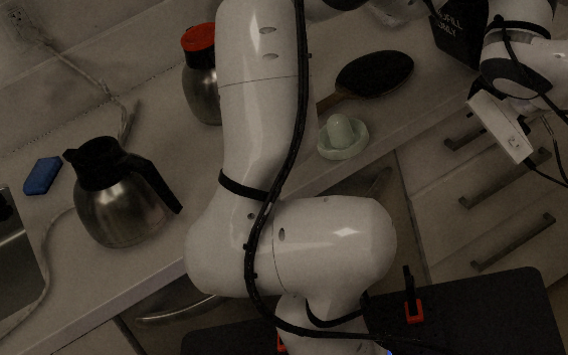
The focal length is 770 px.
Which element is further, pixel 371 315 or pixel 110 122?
pixel 110 122

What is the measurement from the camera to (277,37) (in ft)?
2.79

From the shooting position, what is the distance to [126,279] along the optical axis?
4.507 ft

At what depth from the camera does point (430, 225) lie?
1.66 meters

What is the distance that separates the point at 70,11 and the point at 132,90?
0.755ft

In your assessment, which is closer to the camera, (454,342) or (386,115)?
(454,342)

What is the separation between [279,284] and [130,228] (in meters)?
0.59

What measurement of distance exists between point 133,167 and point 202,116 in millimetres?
318

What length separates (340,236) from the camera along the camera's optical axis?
33.03 inches

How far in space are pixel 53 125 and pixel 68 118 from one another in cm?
3.7

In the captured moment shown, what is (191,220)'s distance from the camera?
1439 millimetres

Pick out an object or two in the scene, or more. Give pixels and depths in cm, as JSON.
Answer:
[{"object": "drawer", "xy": [437, 222], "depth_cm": 166.6}, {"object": "blue sponge", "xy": [40, 180], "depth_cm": 164.3}, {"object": "black table tennis paddle", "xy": [369, 73], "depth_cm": 159.8}, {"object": "large steel coffee pot", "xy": [120, 186], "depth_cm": 137.2}]

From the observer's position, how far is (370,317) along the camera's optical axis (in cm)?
122.8

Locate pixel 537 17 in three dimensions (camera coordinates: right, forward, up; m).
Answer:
(0.375, 1.127, 0.237)

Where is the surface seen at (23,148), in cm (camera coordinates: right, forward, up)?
(-59.7, 180.2, 6.7)

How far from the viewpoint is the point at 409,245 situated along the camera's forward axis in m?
1.66

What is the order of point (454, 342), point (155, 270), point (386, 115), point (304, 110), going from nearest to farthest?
point (304, 110)
point (454, 342)
point (155, 270)
point (386, 115)

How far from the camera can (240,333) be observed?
130.1 centimetres
